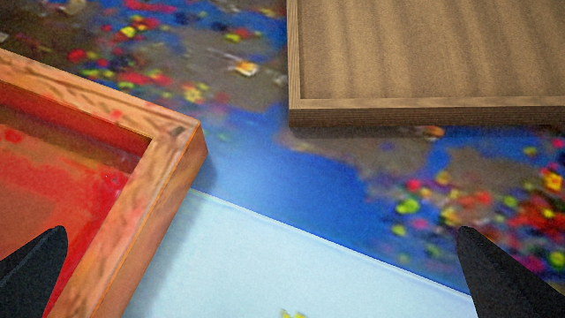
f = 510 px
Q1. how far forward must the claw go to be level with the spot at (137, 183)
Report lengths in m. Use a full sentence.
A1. The spot at (137, 183) lies ahead of the gripper tips, along the gripper axis, by 0.163 m.

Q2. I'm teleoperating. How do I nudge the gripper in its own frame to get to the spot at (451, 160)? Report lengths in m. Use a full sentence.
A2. Using the gripper's own axes, the move from the fingertips to the spot at (451, 160) is 0.124 m to the right, 0.103 m down and 0.218 m forward.

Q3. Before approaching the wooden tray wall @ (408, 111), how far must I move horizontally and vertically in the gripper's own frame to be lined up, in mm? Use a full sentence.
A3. The in-plane displacement from the gripper axis to the wooden tray wall @ (408, 111) amounts to 92 mm to the right and 71 mm down.

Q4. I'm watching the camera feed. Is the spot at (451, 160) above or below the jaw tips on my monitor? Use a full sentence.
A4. In the 2D image, the spot at (451, 160) is above the jaw tips.

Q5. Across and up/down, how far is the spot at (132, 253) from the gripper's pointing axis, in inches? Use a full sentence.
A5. In the gripper's frame, pointing the fingers straight at the spot at (132, 253) calls for a shift of 3.2 in to the left and 4.7 in down.

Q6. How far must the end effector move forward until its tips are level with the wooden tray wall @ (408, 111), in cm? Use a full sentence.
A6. Projected onto the approach axis, the distance from the fingertips to the wooden tray wall @ (408, 111) comes to 23.0 cm.

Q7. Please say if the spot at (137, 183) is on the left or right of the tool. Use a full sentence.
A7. In this image, the spot at (137, 183) sits on the gripper's left.

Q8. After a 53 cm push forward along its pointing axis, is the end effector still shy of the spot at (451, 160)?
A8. no

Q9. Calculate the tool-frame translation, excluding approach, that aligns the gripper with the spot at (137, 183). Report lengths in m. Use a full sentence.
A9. The in-plane displacement from the gripper axis to the spot at (137, 183) amounts to 0.082 m to the left and 0.089 m down.

